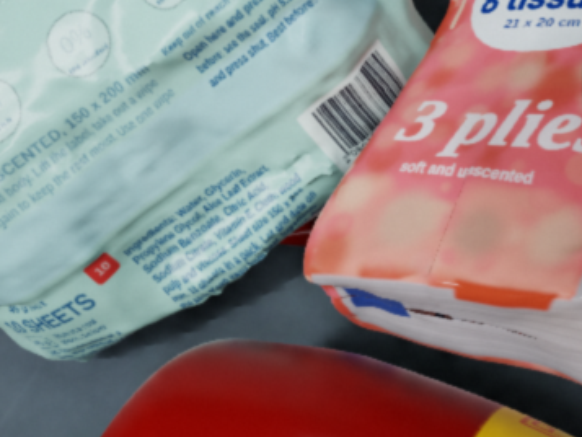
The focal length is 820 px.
Query: how far away is the wet wipes pack @ (57, 88) from the camera in this shot
Measure in centimeters. Leave out the unit.
Result: 14.4
Query: What's the depth of the spot at (31, 188) in this frame? Measure in centimeters. Leave out the unit.
Result: 14.7
Query: Let me know the depth of the spot at (427, 429). Measure in centimeters. Leave out the unit.
Result: 10.9
Query: For the log: distance between the spot at (263, 230) and the wet wipes pack @ (57, 88)? Measure in centimeters. Leave out the unit.
Result: 4.4
Query: Measure the straight-line distance from the spot at (274, 364) to the spot at (312, 80). Measure in centimeters. Leave out the unit.
Result: 5.0
Query: Work out how far the spot at (463, 333) is from the camera's viewpoint. Measure in centimeters. Leave out the unit.
Result: 13.2
Query: Distance of the spot at (274, 364) from the lens? Measure in centimeters. Leave out the unit.
Result: 12.3
Query: Estimate how far from the lens the spot at (263, 230) is. Measure in centimeters. Leave out the unit.
Result: 15.7
